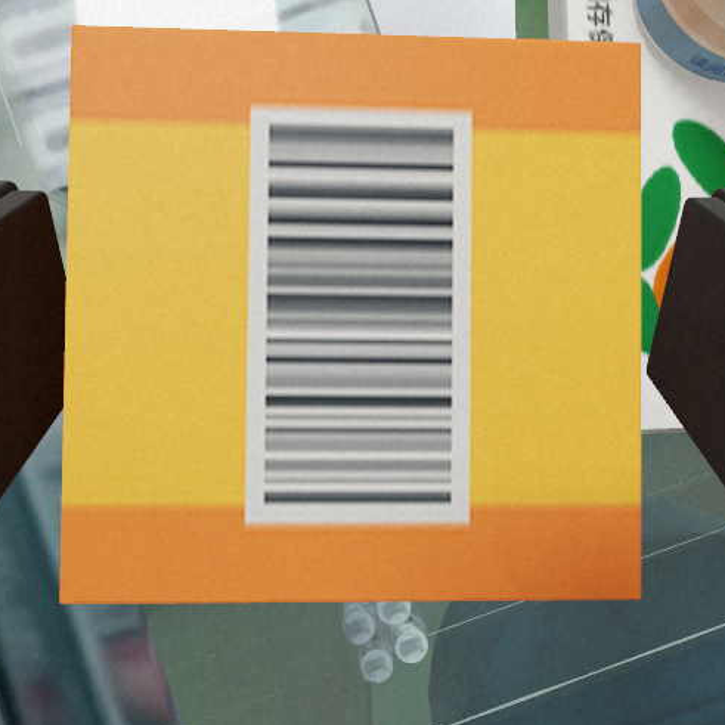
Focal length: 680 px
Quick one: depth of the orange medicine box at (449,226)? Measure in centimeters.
Around 5.5 cm.
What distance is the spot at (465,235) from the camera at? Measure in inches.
Close to 2.2 in.
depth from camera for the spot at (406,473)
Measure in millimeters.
Maybe 56 mm.
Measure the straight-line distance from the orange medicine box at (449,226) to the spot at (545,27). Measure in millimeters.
I'd say 115 mm.
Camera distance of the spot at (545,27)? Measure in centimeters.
Estimated at 14.6 cm.
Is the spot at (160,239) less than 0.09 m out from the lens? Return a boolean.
True
